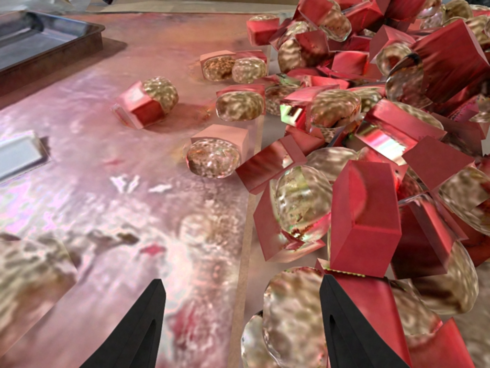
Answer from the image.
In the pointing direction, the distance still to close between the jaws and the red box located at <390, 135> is 17.0 cm.
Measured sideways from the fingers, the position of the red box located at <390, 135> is 14.5 cm to the right.
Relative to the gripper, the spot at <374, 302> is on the right.
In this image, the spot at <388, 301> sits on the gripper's right.
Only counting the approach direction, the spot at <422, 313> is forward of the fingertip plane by 3.2 cm.
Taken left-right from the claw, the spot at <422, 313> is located 13.6 cm to the right.
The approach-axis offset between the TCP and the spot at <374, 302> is 2.6 cm.
